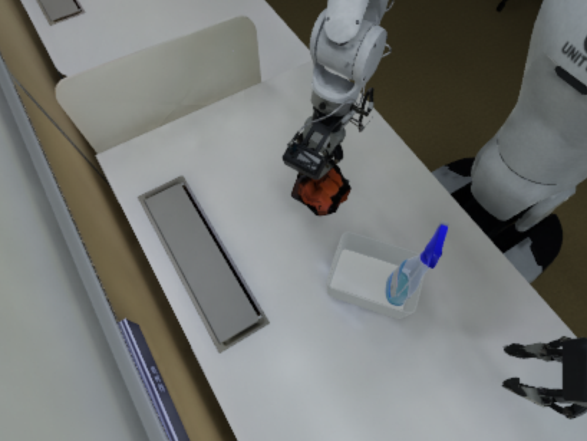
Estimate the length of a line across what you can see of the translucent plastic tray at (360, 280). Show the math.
True span ≈ 16.6 cm
Opposite edges: (366, 308), (387, 242)
Apparent span = √((387 - 366)² + (308 - 242)²) = 69 px
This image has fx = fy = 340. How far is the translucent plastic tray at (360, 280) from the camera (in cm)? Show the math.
Depth = focal length × true span / apparent span = 340 × 16.6 / 69 = 81.8 cm
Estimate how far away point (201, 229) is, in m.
0.914
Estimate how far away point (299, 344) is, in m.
0.813
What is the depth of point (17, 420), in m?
0.318
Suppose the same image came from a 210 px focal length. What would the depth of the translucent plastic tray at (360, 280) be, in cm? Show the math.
Depth = focal length × true span / apparent span = 210 × 16.6 / 69 = 50.5 cm
